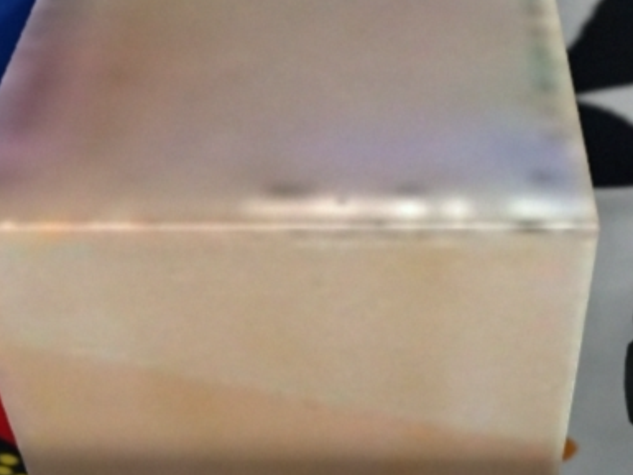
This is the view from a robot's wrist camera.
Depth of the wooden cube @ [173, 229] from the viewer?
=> 4.1 inches
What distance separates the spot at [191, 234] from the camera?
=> 4.1 inches
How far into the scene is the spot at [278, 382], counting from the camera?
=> 4.6 inches
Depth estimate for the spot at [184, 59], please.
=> 4.8 inches
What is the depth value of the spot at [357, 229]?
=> 4.0 inches
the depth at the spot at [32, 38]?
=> 4.9 inches
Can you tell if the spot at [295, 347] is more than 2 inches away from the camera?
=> Yes
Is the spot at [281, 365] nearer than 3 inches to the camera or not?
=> No
